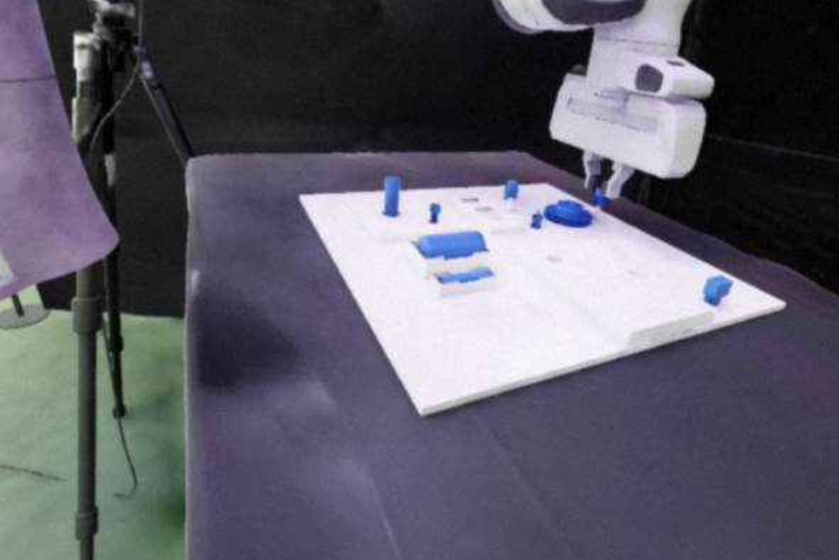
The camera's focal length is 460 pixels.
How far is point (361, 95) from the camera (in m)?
1.185
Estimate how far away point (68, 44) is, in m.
1.162
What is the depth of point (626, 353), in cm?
34.5
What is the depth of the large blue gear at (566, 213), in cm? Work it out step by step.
Physical size ≈ 6.3 cm
Edges: (543, 211), (593, 216)
Size in the image = √((593 − 543)² + (216 − 211)²) = 50 px
Distance from the camera = focal length × physical size / size in the image = 460 × 6.3 / 50 = 58.0 cm
